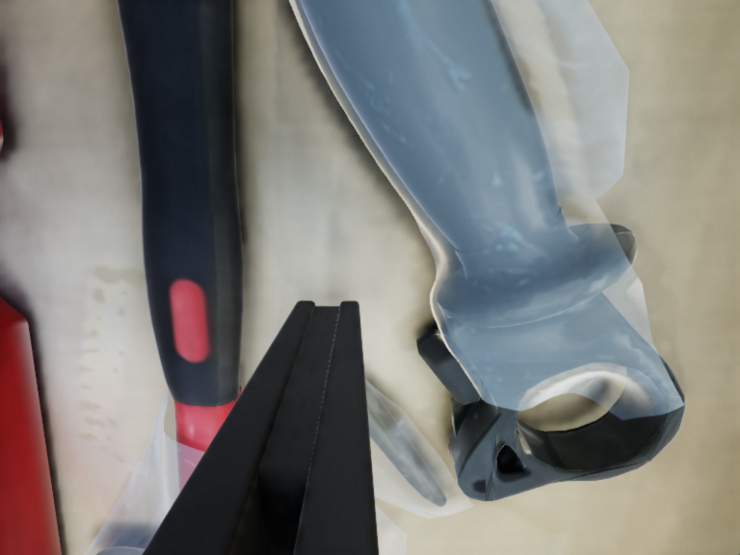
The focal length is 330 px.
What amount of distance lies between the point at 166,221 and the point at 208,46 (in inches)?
1.49

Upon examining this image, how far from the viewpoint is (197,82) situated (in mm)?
67

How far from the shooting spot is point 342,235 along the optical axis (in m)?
0.093

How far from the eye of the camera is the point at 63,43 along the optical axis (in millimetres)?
78

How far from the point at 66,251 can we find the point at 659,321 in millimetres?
179

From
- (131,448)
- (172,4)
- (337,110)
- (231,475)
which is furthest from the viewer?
(131,448)

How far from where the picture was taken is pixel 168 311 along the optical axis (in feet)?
0.267

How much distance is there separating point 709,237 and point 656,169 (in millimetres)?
27

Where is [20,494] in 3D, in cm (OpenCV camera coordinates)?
(-11.1, 6.9, 10.3)

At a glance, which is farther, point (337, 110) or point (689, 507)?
point (689, 507)

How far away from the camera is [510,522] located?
5.03 inches

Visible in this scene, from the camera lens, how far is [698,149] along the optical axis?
0.086 m

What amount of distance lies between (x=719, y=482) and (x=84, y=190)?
233mm

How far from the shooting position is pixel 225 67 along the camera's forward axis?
0.229 feet

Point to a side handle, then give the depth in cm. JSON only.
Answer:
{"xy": [509, 168], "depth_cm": 5.9}

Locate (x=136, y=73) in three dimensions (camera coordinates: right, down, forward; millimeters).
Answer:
(-49, -43, 68)

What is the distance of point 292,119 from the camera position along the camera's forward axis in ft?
0.274

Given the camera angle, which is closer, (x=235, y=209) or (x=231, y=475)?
(x=231, y=475)
